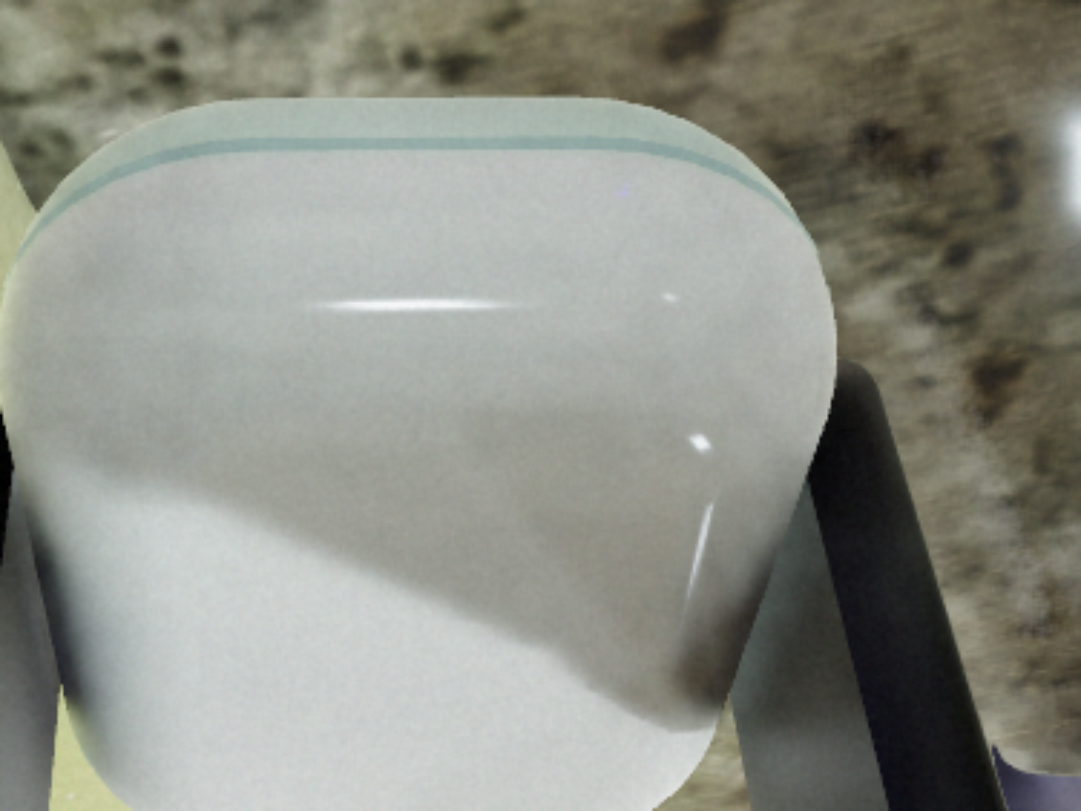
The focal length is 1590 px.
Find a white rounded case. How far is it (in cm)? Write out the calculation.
Location: (524, 496)
Edges: (17, 475), (805, 475)
Size in the image = 805 - 17 = 788 px
True size ≈ 4.0 cm
Distance = focal length * true size / size in the image = 1590 * 4.0 / 788 = 8.1 cm
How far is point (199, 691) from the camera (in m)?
0.09
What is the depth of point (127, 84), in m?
0.15
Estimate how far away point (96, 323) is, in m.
0.08
